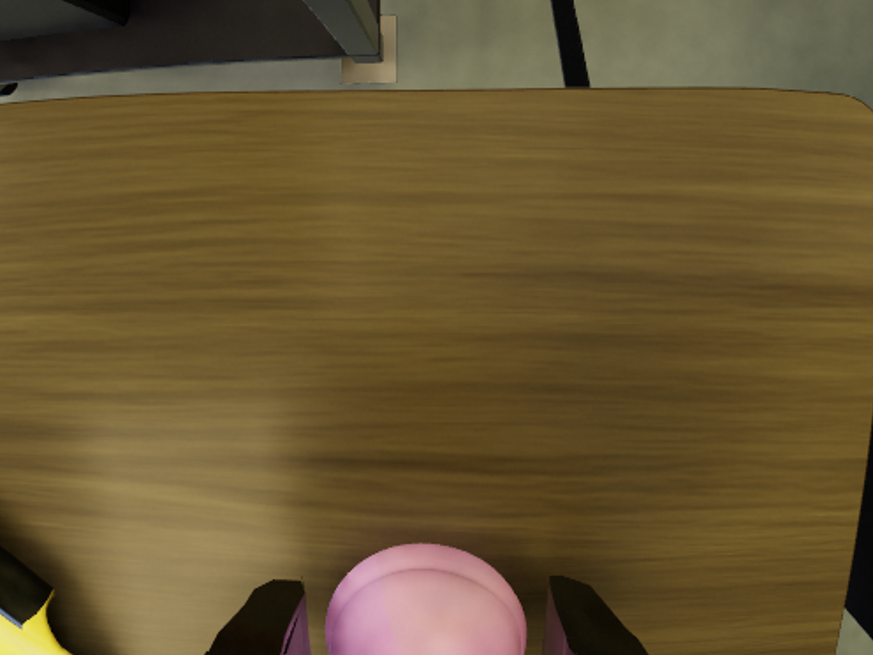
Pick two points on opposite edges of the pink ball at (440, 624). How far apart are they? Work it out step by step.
Physical span ≈ 4.3 cm
Opposite edges: (326, 624), (526, 624)
Span in the image = 526 - 326 = 200 px
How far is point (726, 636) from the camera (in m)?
0.197
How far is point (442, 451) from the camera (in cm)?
18.8
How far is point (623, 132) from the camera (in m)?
0.176
